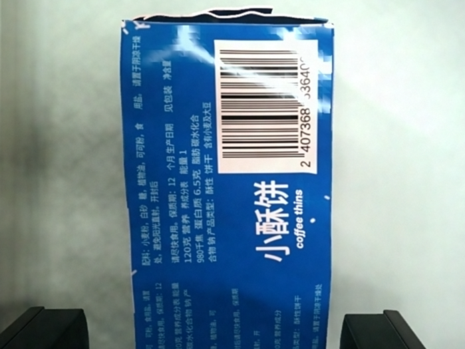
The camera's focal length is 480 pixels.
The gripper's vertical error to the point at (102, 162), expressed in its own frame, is 44 mm up.
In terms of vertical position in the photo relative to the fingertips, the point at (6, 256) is further up.
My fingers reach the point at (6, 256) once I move 80 mm left, 11 mm up and 34 mm forward.
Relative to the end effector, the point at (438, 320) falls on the right.
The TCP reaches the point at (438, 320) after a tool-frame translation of 82 mm right, 18 mm down and 45 mm forward.
